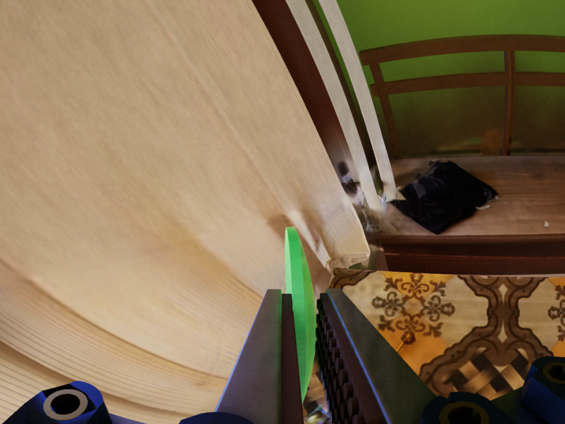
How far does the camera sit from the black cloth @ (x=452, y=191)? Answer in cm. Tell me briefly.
Seen from the camera, the black cloth @ (x=452, y=191) lies at a depth of 87.6 centimeters.
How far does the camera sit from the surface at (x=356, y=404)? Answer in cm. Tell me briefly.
Seen from the camera, the surface at (x=356, y=404) lies at a depth of 3.2 centimeters.
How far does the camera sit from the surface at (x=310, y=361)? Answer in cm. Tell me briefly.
Seen from the camera, the surface at (x=310, y=361) lies at a depth of 6.9 centimeters.
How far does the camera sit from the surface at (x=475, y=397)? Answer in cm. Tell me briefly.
Seen from the camera, the surface at (x=475, y=397) lies at a depth of 2.1 centimeters.
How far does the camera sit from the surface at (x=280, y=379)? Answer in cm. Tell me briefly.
Seen from the camera, the surface at (x=280, y=379) lies at a depth of 3.7 centimeters.
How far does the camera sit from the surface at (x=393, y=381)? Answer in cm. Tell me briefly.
Seen from the camera, the surface at (x=393, y=381) lies at a depth of 3.4 centimeters.
